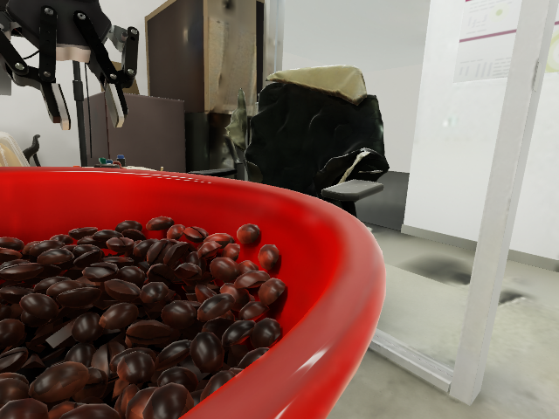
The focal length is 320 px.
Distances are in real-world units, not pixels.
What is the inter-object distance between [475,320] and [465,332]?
5.5 cm

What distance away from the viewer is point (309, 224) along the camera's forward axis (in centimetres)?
8.7

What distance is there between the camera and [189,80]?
4.977 ft

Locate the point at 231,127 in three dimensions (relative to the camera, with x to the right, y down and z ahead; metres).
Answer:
(-0.204, -0.344, 1.331)

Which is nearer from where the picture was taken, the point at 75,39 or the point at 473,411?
the point at 75,39

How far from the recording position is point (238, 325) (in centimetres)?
7.4

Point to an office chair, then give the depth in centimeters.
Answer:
(345, 189), 88.9 centimeters

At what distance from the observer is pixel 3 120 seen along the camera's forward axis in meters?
1.53

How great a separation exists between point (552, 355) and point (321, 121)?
1.33 m

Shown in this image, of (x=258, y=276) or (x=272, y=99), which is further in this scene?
(x=272, y=99)

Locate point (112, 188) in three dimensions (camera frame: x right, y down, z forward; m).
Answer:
(-0.073, -0.009, 0.139)

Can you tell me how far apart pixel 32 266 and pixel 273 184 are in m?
1.20

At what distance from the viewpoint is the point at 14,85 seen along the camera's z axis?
1.53 meters

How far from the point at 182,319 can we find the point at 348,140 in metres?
1.10

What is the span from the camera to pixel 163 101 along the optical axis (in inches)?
55.28

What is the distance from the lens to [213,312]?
2.99 inches

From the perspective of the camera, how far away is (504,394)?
1.07 m

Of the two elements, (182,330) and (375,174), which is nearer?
(182,330)
